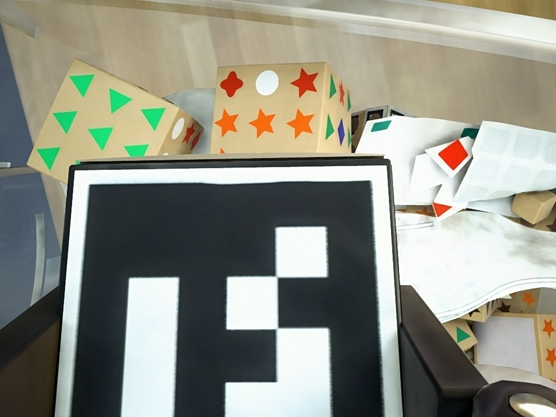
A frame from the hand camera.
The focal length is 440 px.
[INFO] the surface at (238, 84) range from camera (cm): 21.2
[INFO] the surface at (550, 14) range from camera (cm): 42.9
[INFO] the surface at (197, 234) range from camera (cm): 7.4
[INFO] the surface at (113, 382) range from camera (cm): 7.0
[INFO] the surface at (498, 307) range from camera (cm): 37.2
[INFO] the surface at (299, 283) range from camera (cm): 7.2
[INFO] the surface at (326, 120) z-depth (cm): 20.0
